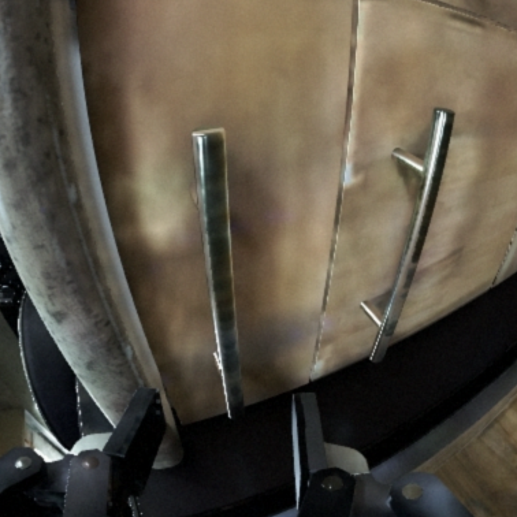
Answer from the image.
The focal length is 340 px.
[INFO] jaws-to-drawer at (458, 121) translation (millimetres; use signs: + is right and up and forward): (+150, +120, +118)
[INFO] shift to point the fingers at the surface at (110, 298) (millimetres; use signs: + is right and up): (-54, +29)
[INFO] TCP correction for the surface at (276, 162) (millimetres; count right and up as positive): (+20, +86)
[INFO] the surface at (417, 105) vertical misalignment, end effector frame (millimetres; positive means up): +124
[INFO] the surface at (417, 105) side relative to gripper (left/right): right
